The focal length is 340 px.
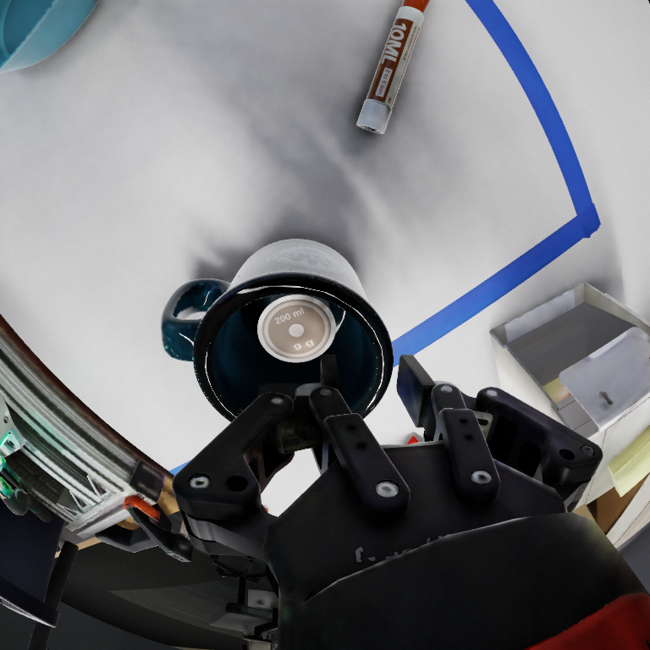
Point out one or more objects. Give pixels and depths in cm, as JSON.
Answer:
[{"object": "marker", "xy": [397, 45], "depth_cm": 15.2}]

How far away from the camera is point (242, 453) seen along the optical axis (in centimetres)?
9.1

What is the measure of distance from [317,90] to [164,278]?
0.174 m

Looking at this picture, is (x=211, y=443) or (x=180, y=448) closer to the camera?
(x=211, y=443)

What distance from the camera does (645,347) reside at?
0.157m

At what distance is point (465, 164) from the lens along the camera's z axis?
205mm

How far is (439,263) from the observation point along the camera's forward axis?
0.240 metres

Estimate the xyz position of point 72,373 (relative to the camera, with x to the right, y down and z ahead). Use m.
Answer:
(-0.257, 0.050, 0.272)

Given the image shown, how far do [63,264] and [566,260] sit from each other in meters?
0.437

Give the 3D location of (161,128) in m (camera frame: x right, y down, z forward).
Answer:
(-0.112, -0.135, 0.183)

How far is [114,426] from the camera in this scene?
1.002 feet

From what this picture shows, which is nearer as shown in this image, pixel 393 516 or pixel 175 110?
pixel 393 516

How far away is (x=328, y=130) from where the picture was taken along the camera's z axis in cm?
19.3

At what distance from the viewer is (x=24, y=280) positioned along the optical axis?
8.78 inches

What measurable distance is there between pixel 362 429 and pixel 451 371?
0.217m

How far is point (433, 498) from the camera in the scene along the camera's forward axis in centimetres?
7.6

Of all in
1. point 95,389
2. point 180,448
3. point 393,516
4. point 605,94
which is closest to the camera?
point 393,516

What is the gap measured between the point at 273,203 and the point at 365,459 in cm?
18.2
